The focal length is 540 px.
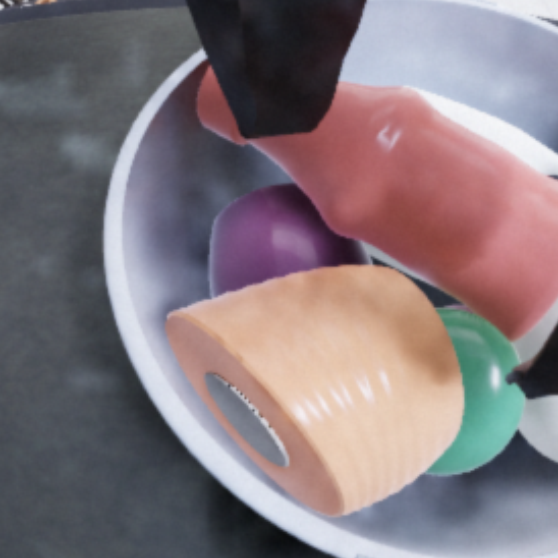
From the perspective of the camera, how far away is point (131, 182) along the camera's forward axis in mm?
89

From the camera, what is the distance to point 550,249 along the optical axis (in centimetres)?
7.6

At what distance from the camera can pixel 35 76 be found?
0.188 metres

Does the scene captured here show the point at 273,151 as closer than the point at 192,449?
No

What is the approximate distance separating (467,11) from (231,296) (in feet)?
0.311

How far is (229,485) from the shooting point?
0.062 meters

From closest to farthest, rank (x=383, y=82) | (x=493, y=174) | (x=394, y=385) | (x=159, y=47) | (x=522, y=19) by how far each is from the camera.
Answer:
(x=394, y=385)
(x=493, y=174)
(x=522, y=19)
(x=383, y=82)
(x=159, y=47)

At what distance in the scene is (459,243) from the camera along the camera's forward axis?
0.271 feet

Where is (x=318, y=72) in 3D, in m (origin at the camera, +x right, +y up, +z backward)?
(0.006, 0.029, -0.072)

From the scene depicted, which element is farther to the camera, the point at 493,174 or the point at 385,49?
the point at 385,49

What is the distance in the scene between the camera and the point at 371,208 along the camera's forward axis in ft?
0.289

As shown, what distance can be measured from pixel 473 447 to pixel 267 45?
0.068 m

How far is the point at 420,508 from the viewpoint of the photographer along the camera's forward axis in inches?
3.78

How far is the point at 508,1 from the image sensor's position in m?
1.495

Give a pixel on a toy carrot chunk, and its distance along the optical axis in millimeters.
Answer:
(314, 373), 58 millimeters

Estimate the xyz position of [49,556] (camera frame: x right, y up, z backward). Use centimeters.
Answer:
(-5.2, -6.4, -10.4)

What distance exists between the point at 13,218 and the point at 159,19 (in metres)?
0.107

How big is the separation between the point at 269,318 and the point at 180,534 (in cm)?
7.1
